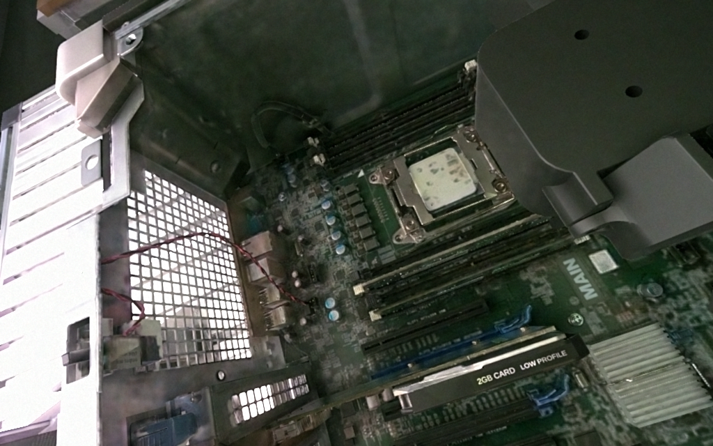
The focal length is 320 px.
- closer one? the silver cpu chip at (450, 178) / the graphics card at (546, 350)
- The graphics card sits closer.
- Compared with the surface at (315, 251), is the green ram stick at (431, 262) farther from the camera?
- No
- Tell me the distance between the green ram stick at (431, 262) and the graphics card at (546, 350).
- Approximately 9 cm.
- What is the distance between the camera and the installed ram stick at (533, 253)?
- I'd estimate 19 cm.
- is the camera less than 30 cm away from the surface at (505, 378)
- Yes
- The surface at (1, 436): less than 10 cm from camera?
- No
- In this picture, how far from the camera is the surface at (271, 12)?
- Approximately 19 cm.
